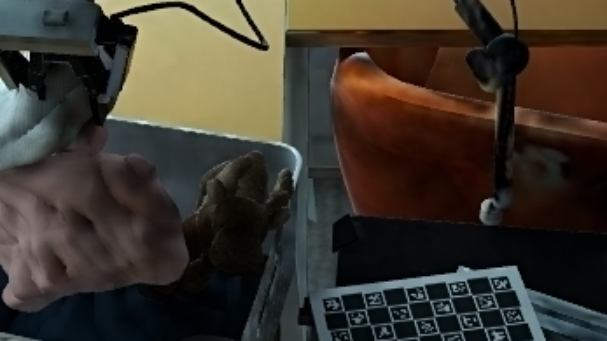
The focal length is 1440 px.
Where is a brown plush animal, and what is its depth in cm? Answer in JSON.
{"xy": [226, 231], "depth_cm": 125.5}
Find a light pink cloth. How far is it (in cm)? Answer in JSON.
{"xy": [104, 245], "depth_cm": 124.0}
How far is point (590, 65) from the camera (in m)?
2.143
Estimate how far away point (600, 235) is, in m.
1.464
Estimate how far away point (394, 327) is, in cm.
132.5
